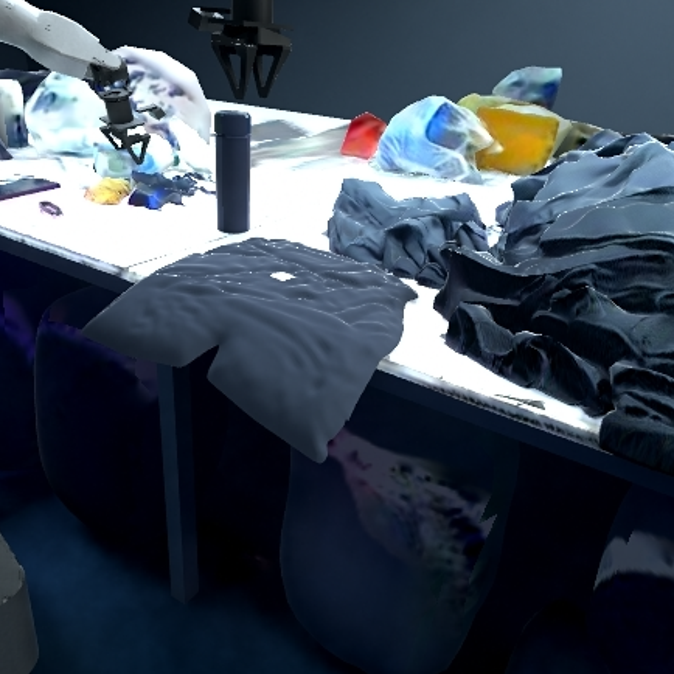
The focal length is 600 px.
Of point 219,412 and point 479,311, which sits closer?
point 479,311

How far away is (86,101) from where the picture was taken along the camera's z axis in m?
1.613

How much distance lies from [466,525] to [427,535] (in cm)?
6.2

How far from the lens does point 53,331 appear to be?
4.138 feet

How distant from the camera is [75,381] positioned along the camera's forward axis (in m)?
1.229

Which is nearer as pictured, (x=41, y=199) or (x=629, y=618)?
(x=629, y=618)

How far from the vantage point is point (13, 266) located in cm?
145.5

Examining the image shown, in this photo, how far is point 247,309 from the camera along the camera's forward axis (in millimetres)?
800

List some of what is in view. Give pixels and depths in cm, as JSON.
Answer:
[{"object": "dark grey garment", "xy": [308, 342], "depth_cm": 73.4}, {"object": "dark flask", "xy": [227, 138], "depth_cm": 105.5}]

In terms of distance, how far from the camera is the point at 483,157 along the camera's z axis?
1865mm

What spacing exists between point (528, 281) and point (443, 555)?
1.449 feet

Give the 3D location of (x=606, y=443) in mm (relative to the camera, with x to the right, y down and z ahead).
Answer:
(265, 103, 582)

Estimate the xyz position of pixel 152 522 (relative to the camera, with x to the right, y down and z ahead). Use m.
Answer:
(-0.389, 0.390, 1.346)

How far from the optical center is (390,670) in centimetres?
106.9

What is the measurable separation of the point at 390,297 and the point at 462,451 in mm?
243

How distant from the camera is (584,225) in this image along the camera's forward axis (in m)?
0.755

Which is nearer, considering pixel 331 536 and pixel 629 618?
pixel 629 618

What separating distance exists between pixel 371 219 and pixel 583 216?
417 millimetres
